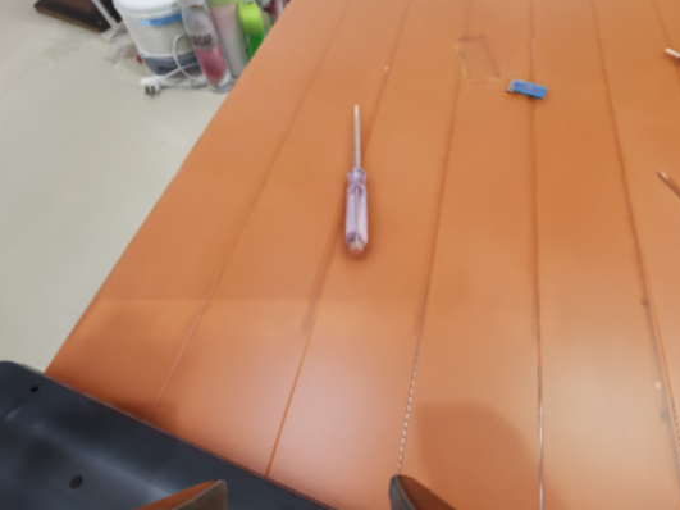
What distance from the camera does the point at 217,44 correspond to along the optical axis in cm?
89.9

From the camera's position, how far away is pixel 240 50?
923mm

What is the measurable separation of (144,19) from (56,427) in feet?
3.364

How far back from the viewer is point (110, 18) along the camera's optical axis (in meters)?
1.079

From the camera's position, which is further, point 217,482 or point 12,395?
point 12,395

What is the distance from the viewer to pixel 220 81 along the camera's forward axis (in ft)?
3.174

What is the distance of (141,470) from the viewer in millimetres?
124

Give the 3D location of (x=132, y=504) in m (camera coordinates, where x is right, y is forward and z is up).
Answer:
(-0.076, 0.118, -0.092)

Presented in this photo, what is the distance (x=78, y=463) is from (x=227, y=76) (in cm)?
107.1

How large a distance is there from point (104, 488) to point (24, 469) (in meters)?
0.033

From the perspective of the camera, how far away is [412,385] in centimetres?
15.4

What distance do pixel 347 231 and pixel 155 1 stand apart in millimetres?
1001

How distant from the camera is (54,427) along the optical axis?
133 mm

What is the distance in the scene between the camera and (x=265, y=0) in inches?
36.44

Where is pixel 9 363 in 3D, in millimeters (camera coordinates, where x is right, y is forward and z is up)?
(-155, 153, -51)

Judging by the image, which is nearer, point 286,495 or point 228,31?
point 286,495

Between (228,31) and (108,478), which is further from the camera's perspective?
(228,31)
